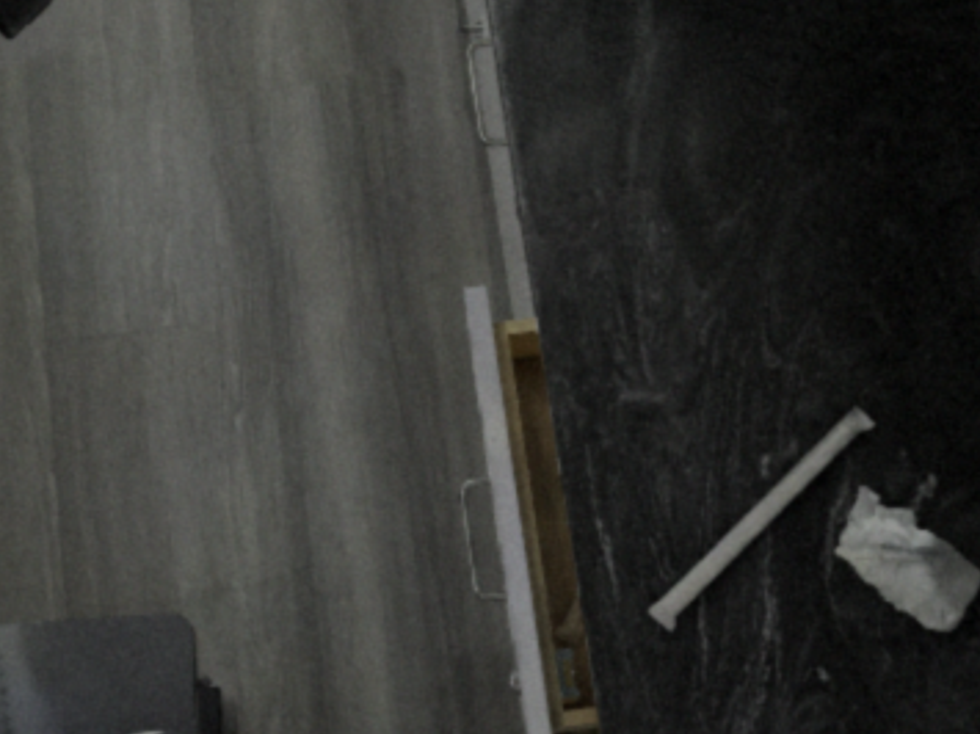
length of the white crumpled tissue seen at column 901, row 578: 0.12 m
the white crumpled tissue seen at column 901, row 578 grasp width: 0.06 m
